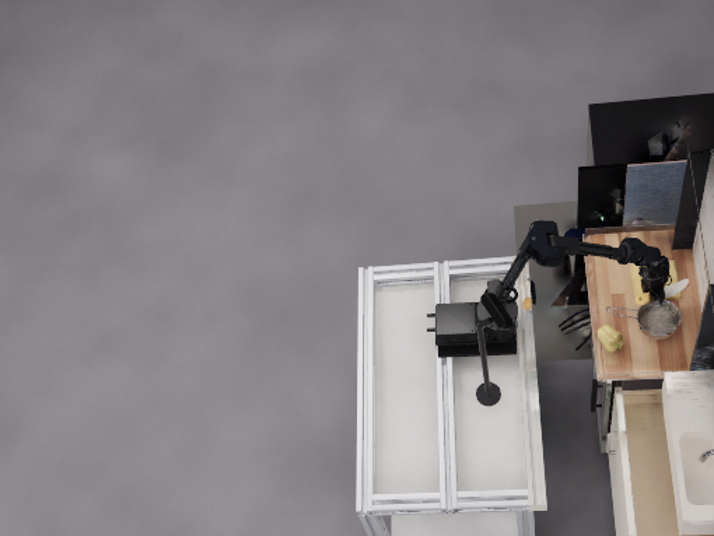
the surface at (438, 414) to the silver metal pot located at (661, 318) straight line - 58 centimeters.
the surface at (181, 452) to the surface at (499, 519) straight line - 100 centimeters.
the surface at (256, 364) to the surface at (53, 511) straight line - 75 centimeters.
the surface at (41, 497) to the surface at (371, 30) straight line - 199 centimeters.
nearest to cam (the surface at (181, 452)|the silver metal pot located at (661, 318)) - The silver metal pot located at (661, 318).
